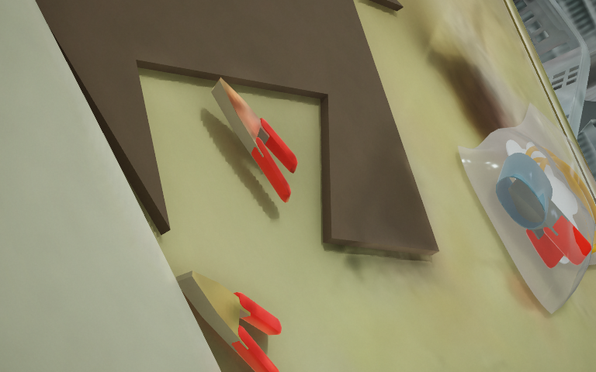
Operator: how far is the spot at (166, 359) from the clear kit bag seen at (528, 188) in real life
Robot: 199 mm
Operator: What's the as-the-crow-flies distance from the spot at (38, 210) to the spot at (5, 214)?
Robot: 9 mm
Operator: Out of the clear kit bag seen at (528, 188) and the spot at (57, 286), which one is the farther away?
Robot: the clear kit bag seen at (528, 188)
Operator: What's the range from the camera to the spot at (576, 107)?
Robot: 1272 mm
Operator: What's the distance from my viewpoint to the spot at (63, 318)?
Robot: 236 mm
